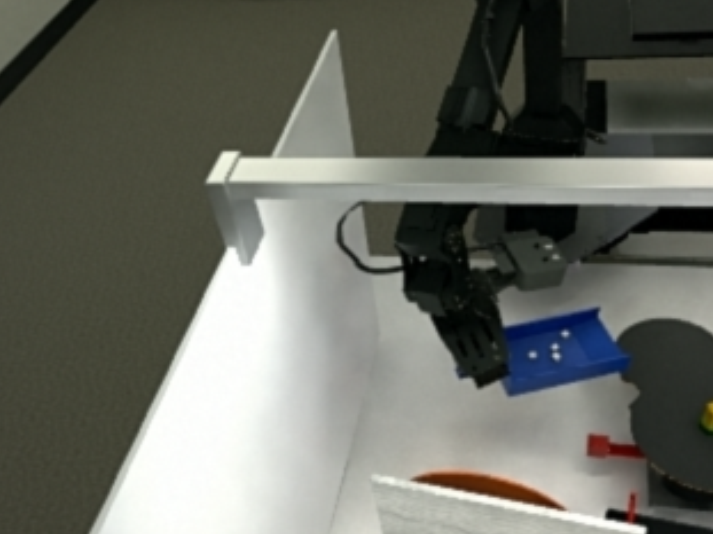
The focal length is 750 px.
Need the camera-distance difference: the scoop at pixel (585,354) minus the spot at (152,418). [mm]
393
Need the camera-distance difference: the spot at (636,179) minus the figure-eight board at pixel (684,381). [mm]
-383
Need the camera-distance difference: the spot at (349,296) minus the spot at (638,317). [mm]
-148
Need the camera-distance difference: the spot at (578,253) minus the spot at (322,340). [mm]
215
